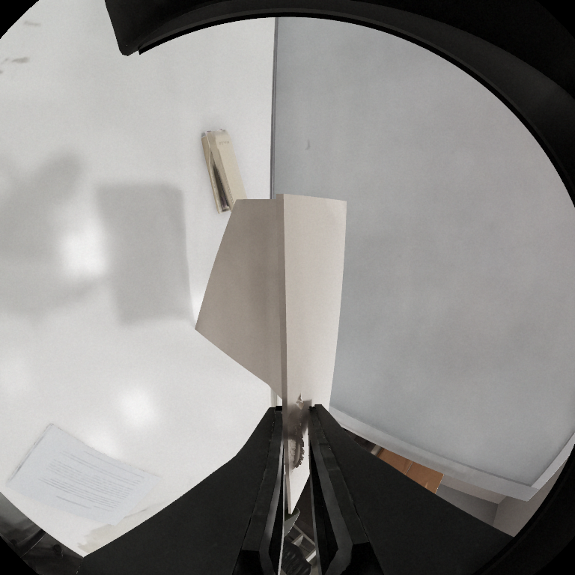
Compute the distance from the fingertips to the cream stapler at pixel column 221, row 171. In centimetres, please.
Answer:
26.2
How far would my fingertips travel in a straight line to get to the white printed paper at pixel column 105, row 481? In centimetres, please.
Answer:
37.8
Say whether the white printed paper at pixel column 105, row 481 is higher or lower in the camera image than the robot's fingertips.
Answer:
lower
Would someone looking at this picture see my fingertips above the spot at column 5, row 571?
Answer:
yes
